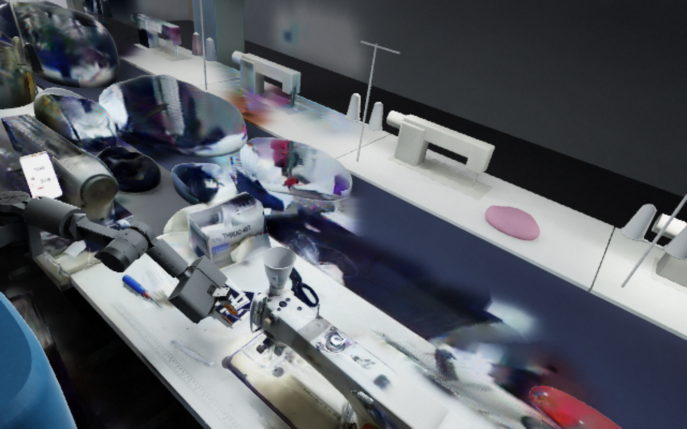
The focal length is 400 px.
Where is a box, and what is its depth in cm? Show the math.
Pixel: (221, 231)
Opposite edges: (191, 246), (265, 218)
Size in the image = √((265 − 191)² + (246 − 218)²) = 79 px
Physical size ≈ 24.4 cm
Distance from the camera = focal length × physical size / size in the image = 400 × 24.4 / 79 = 123.5 cm
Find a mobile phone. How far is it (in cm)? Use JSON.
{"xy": [35, 174], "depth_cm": 109.5}
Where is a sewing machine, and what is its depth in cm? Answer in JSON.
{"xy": [307, 396], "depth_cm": 92.9}
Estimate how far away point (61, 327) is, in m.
1.846
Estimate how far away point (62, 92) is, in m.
1.785
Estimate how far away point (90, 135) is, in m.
1.671
